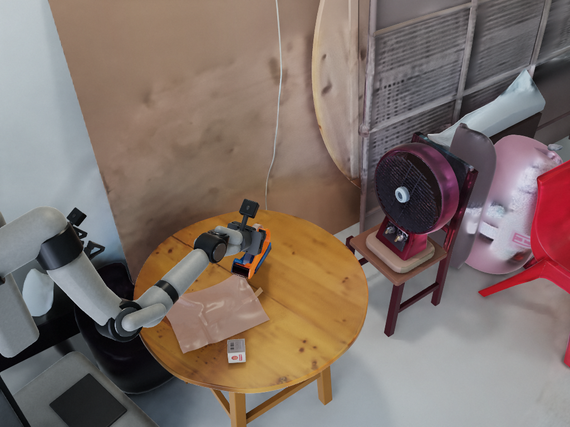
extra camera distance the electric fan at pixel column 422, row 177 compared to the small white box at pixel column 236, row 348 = 0.4 m
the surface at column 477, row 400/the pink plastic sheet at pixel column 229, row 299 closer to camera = the pink plastic sheet at pixel column 229, row 299
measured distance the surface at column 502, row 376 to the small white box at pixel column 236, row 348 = 1.1 m
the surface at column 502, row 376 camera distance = 2.1 m
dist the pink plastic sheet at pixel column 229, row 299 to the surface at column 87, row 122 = 0.7 m
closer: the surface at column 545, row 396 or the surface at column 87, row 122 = the surface at column 87, row 122
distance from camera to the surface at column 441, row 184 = 1.8 m
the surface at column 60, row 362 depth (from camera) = 1.9 m
